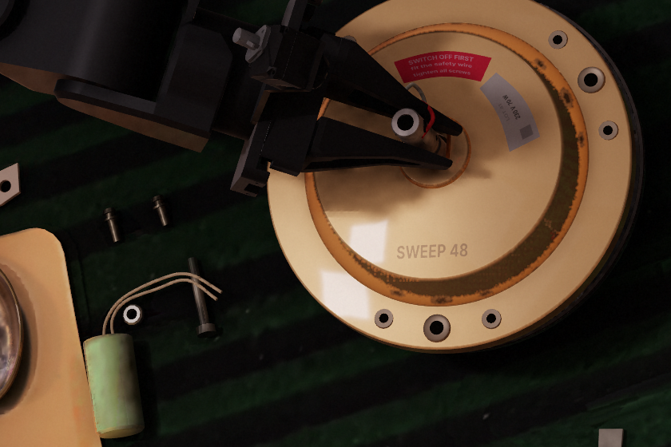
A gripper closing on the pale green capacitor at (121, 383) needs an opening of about 0.03 meters.
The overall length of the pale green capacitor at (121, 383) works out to 0.06 meters.
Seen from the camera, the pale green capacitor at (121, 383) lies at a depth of 1.58 meters.
